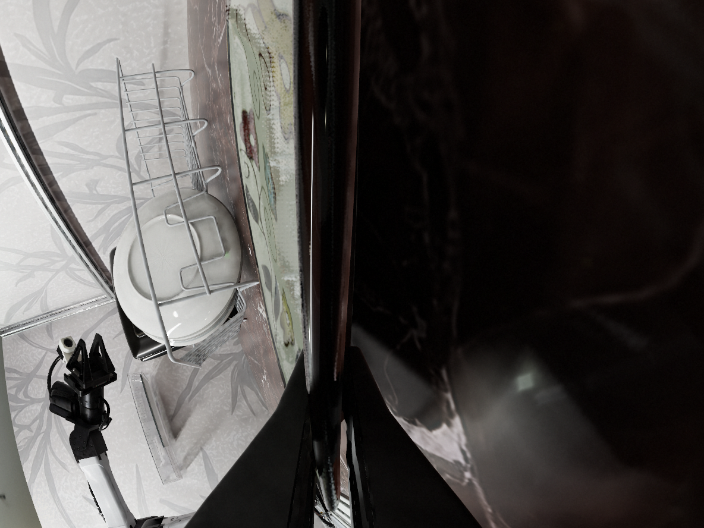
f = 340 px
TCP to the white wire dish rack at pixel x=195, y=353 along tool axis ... 17.6 cm
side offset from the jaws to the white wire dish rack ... Left 16.0 cm
